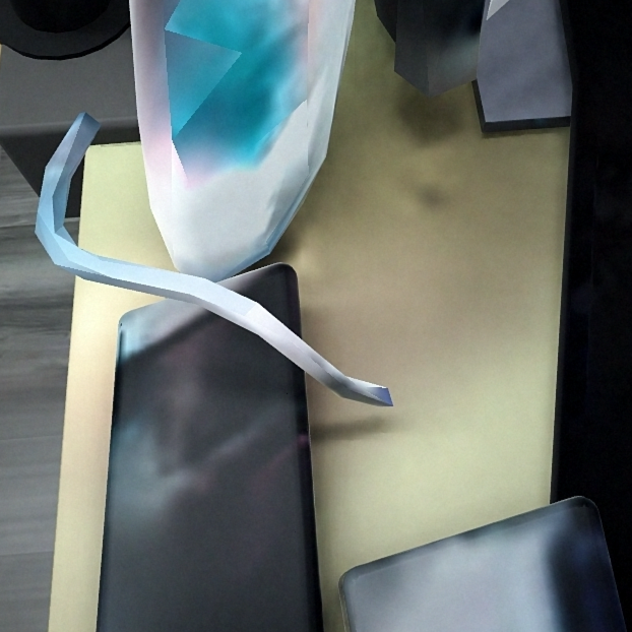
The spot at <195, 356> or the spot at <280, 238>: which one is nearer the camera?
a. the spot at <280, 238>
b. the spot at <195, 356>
b.
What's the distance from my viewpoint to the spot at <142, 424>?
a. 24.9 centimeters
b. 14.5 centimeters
b.
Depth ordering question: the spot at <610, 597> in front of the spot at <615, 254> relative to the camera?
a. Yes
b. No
a.
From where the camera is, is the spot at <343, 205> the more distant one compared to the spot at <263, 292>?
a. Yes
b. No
a.
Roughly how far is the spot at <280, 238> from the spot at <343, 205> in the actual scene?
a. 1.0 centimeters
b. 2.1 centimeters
b.
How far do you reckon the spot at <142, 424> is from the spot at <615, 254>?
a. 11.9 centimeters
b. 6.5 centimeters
a.
